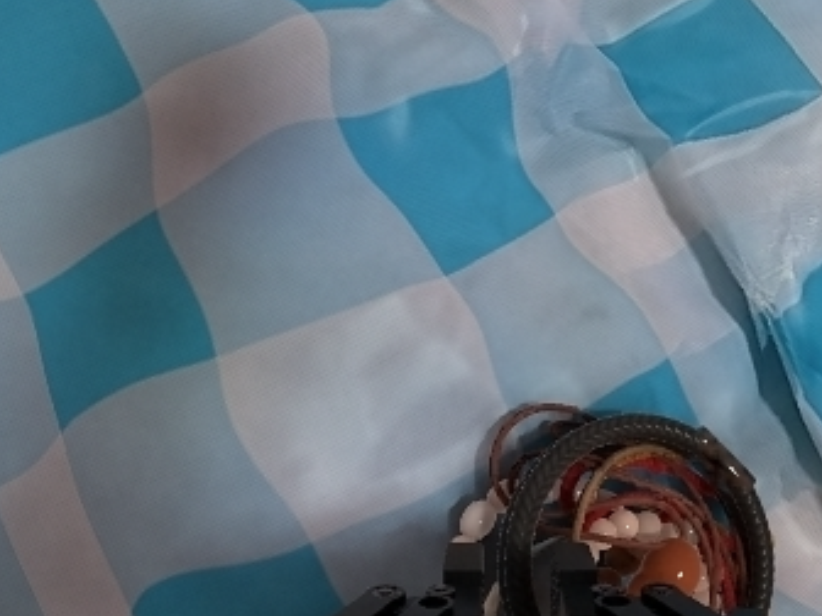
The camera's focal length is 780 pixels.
Relative to the gripper, how far over to the left or right is the dark red cord necklace at (671, 563)? A rough figure will do. Write numbers in words.
=> right four centimetres
Relative to the gripper, how far over to the left or right is the dark braided bangle at (749, 529)? A rough figure will do. Write numbers in words.
=> right six centimetres
Relative to the gripper, how far over to the left or right is the surface at (201, 262)? A rough figure will do. Write numbers in words.
=> left eight centimetres
Relative to the gripper, how far over to the left or right is the surface at (299, 363)? A rough figure will do. Write numbers in words.
=> left five centimetres
Distance the end effector must still advance to come level with the dark braided bangle at (749, 529)? A rough figure will do. Write numbers in words.
=> three centimetres
In the camera on the hand, the surface at (299, 363) is how much up or down from the gripper center line? A rough figure will do. Write numbers in words.
=> up five centimetres
Estimate how far from the lens the dark red cord necklace at (671, 563) is. A rough figure will do. Write numbers in words.
=> eighteen centimetres
